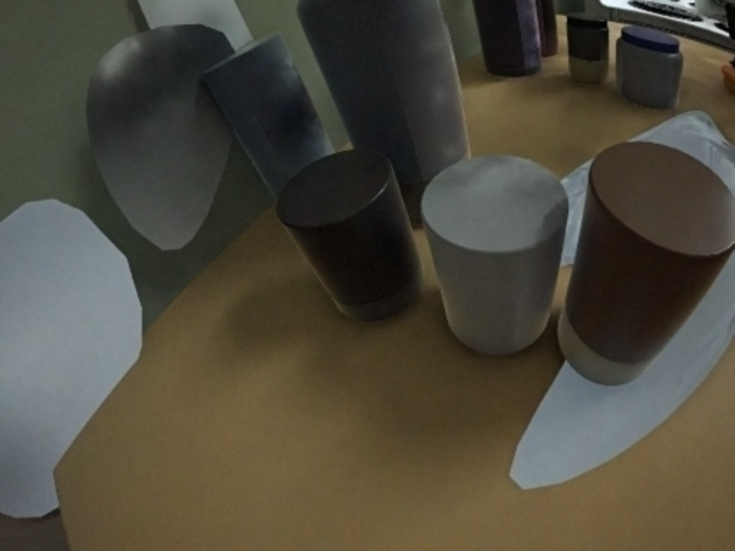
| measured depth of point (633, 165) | 8.9 cm |
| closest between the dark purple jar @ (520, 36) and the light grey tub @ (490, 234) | the light grey tub |
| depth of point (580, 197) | 19.7 cm |
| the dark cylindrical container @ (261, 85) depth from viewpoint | 21.0 cm |
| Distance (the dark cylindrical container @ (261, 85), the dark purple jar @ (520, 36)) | 32.4 cm |
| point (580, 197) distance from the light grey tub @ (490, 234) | 13.4 cm |
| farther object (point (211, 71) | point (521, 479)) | point (211, 71) |
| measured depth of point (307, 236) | 15.6 cm |
